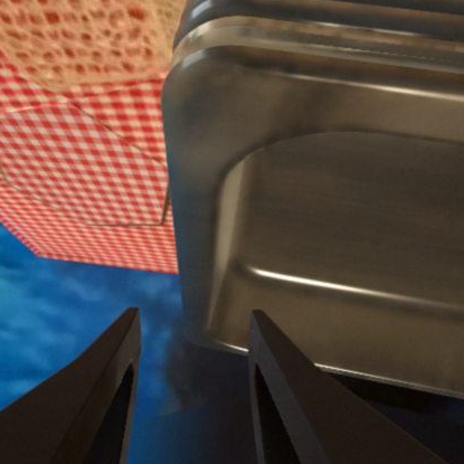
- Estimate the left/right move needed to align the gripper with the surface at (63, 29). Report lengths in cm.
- left: 6.8 centimeters
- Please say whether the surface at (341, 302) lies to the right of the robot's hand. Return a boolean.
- true
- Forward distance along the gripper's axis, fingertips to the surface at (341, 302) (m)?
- 0.154 meters
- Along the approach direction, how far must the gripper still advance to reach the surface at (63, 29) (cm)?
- 14.2 centimeters
